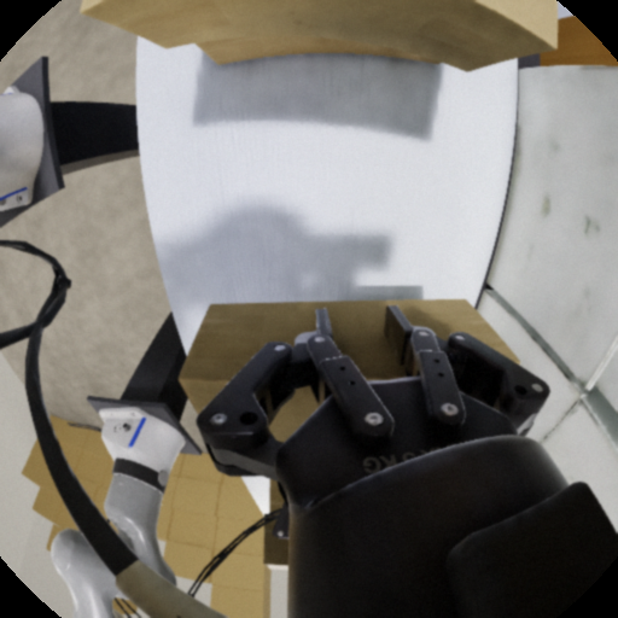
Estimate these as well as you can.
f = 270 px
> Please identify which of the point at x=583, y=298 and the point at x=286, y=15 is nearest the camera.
the point at x=286, y=15
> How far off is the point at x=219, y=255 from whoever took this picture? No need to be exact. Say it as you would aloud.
twelve inches
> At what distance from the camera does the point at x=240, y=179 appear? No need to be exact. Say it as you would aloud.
ten inches
